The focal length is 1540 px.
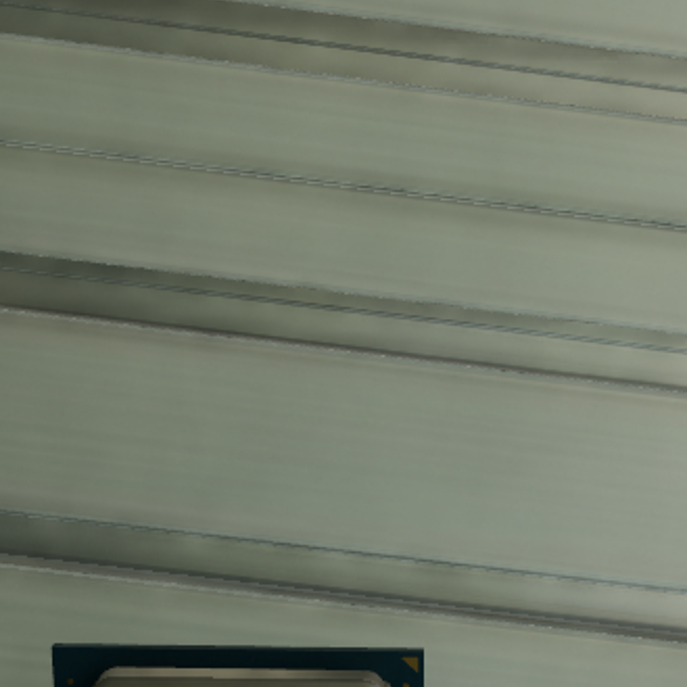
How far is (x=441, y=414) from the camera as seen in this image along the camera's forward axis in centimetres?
23.3

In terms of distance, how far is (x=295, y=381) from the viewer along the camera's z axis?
233 millimetres

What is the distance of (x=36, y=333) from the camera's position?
0.763 feet

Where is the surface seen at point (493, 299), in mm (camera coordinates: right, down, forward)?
(22, -6, 229)

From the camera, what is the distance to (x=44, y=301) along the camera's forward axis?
245mm

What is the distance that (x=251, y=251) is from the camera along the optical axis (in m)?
0.229

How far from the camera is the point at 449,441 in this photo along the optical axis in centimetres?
23.3

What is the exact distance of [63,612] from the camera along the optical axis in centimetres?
24.0

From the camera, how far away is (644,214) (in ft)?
0.743

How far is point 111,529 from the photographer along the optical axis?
25.1 cm
